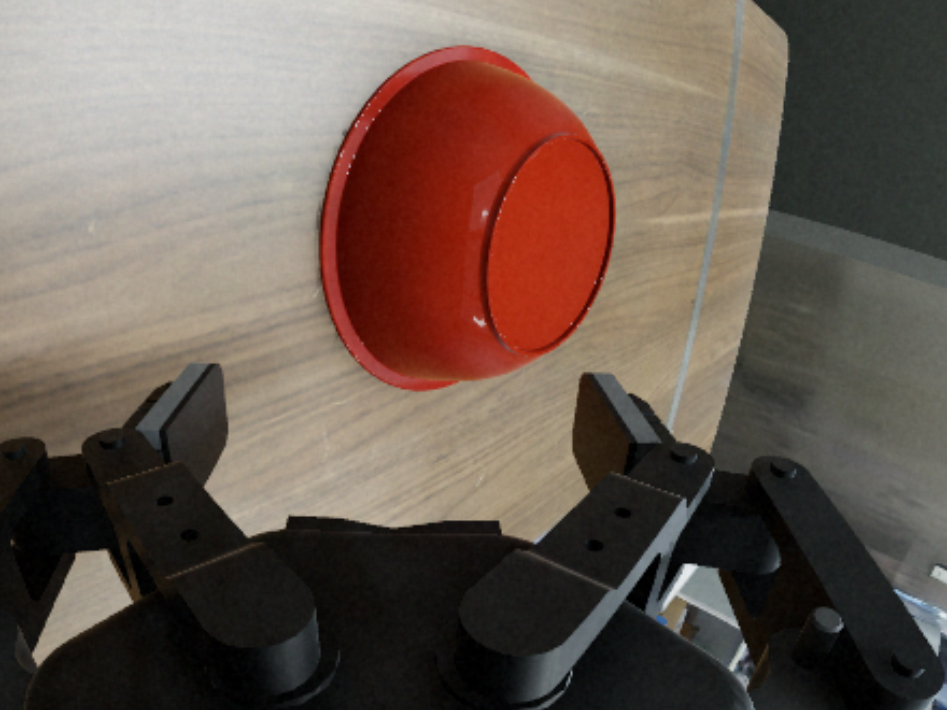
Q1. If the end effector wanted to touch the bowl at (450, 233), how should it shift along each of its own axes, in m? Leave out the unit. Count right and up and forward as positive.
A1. 0.016, 0.026, 0.079

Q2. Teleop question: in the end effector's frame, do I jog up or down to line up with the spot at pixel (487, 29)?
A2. up

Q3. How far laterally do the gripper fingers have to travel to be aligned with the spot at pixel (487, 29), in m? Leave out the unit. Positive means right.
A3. 0.037

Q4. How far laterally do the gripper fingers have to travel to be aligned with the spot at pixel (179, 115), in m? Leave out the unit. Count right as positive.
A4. -0.070

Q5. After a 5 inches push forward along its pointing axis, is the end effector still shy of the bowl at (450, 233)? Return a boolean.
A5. False

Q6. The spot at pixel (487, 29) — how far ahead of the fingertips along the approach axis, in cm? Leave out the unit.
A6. 15.3

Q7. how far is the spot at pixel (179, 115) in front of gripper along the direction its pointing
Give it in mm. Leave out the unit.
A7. 53

